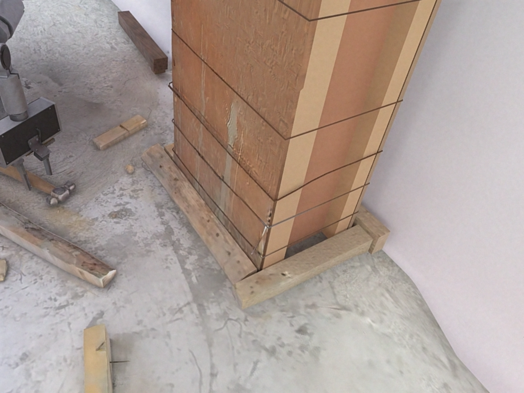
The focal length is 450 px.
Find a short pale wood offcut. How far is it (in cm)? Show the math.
Pixel: (118, 130)
Edges: (95, 145), (145, 118)
Size in the image = sqrt((145 - 95)^2 + (145 - 118)^2) = 57 px
Actual size ≈ 16.3 cm
Depth = focal length * actual size / size in the image = 450 * 16.3 / 57 = 128.7 cm
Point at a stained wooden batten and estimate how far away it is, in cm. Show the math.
Pixel: (65, 256)
Edges: (45, 259), (59, 236)
Size in the image = sqrt((59 - 45)^2 + (259 - 236)^2) = 27 px
Actual size ≈ 5.4 cm
Depth = focal length * actual size / size in the image = 450 * 5.4 / 27 = 90.0 cm
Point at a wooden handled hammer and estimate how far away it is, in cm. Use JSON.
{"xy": [50, 190], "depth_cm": 106.5}
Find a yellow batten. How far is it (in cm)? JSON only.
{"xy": [102, 380], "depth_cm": 73.5}
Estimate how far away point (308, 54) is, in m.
0.617
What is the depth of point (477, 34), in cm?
76.2
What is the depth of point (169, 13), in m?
1.682
